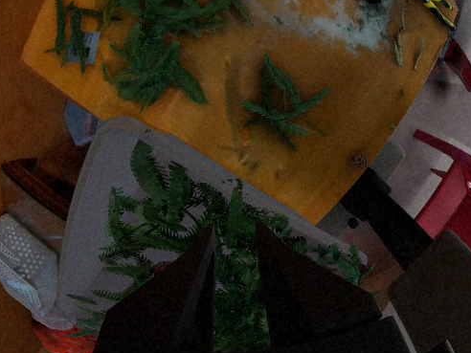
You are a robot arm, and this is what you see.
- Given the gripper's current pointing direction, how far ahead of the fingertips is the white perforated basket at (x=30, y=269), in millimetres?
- around 61 millimetres
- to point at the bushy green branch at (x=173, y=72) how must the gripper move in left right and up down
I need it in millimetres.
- left: 65 millimetres / up: 82 millimetres
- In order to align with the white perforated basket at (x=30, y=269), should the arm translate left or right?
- left
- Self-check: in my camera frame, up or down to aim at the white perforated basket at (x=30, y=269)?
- down
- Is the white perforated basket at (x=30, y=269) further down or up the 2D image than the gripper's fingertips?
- down
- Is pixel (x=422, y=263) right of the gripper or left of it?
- right
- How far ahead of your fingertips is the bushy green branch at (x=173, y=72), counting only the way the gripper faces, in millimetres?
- around 163 millimetres
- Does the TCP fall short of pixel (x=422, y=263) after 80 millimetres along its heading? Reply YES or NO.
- NO
